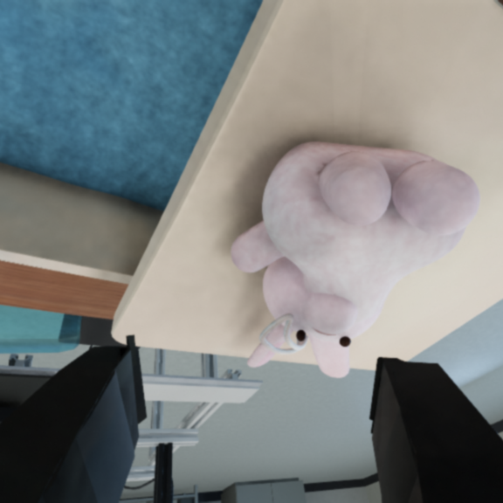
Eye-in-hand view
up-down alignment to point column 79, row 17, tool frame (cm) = up 7.3
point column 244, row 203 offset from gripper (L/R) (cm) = left 0.5
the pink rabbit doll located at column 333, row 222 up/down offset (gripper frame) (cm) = up 3.5
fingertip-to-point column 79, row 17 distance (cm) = 12.0
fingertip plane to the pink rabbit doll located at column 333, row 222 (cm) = 0.9
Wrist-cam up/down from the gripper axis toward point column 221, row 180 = up
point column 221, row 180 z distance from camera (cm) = 9.6
